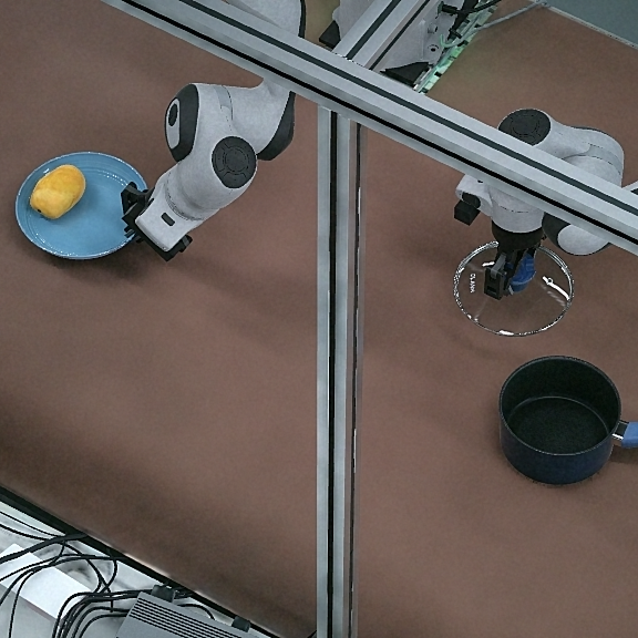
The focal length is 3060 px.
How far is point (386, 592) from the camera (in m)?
4.177
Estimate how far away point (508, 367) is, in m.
4.408
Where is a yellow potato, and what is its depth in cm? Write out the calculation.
Position in the image: (55, 198)
Opposite edges: (38, 211), (79, 170)
Apparent size = sqrt((79 - 38)^2 + (211 - 170)^2) = 58 px
Physical size: about 8.7 cm
Depth = focal length * physical size / apparent size = 3060 * 8.7 / 58 = 459.0 cm
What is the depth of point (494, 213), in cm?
419.2
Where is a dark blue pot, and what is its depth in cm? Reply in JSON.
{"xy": [536, 420], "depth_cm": 434.7}
